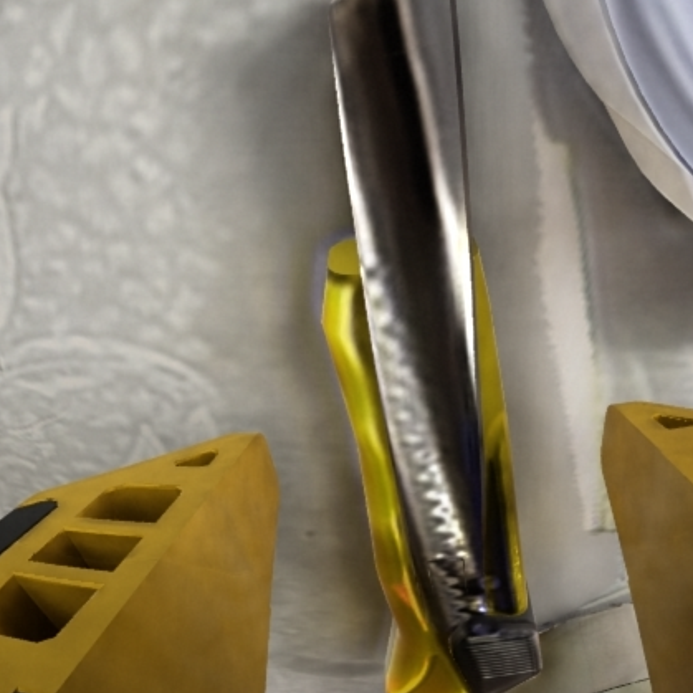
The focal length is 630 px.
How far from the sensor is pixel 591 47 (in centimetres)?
5.9

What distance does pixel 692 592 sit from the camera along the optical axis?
0.063m

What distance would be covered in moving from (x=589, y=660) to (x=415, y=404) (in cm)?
9.7

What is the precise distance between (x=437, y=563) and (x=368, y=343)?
0.047 m

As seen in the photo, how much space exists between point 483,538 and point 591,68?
78 mm

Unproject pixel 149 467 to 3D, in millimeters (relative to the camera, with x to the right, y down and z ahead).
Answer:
(-28, 18, 86)

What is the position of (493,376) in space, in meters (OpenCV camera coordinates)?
(0.021, 0.005, 0.090)

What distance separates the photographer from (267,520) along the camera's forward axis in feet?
0.322

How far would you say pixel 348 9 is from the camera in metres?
0.062

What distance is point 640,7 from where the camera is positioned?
4.7cm

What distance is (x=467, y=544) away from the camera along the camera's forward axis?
0.106m

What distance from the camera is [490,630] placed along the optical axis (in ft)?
0.380

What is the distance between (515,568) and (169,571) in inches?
2.77

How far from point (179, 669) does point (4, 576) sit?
21 millimetres

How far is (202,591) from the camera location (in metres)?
0.071

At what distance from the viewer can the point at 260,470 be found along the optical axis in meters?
0.097

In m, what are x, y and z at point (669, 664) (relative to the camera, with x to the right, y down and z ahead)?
(0.041, 0.045, 0.070)
